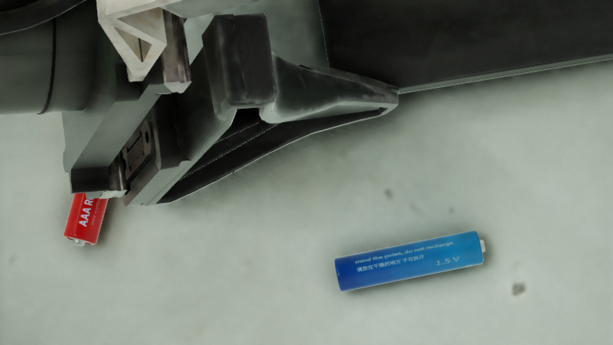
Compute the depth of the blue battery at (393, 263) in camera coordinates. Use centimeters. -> about 45.7cm
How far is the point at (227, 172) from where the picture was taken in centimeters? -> about 45.1cm
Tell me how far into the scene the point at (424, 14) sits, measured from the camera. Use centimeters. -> about 46.6cm
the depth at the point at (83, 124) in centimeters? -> about 40.0cm
